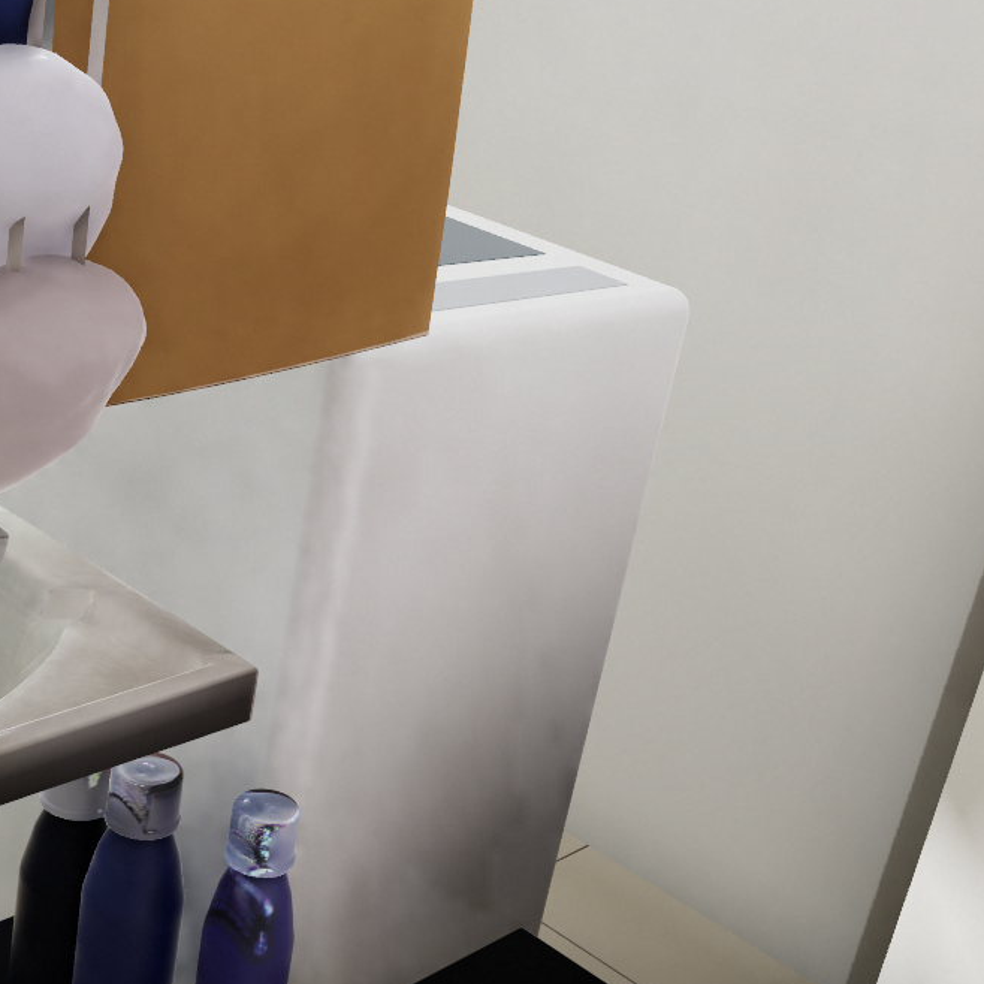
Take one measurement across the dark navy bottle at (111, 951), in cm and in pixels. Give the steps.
Actual span ~ 9.3 cm
Edge pixels: (76, 948), (176, 958)
Span in pixels = sqrt((176 - 76)**2 + (958 - 948)**2) = 100 px
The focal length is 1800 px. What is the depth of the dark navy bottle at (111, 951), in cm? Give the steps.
Distance from the camera = focal length * actual span / span in pixels = 1800 * 9.3 / 100 = 167.4 cm
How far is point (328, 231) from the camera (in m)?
1.28
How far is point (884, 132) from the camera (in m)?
2.21
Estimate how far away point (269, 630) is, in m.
1.64
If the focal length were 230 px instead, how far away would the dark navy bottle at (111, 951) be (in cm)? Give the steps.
Distance from the camera = focal length * actual span / span in pixels = 230 * 9.3 / 100 = 21.4 cm
